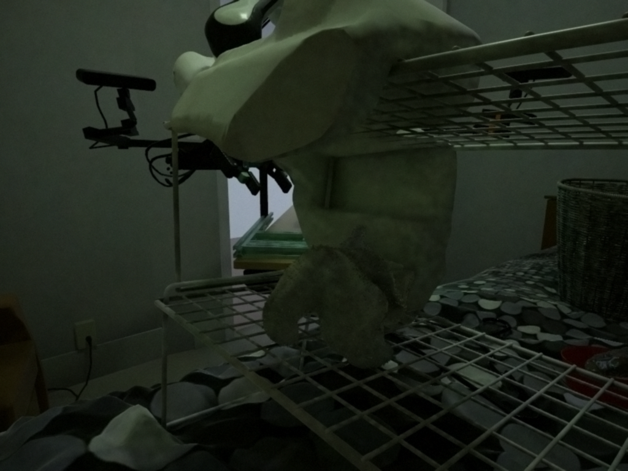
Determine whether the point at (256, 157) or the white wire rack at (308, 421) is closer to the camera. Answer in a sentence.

The point at (256, 157) sits closer.

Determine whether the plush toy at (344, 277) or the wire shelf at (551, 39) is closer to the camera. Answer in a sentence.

The wire shelf sits closer.

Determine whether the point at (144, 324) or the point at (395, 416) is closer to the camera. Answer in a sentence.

The point at (395, 416) sits closer.

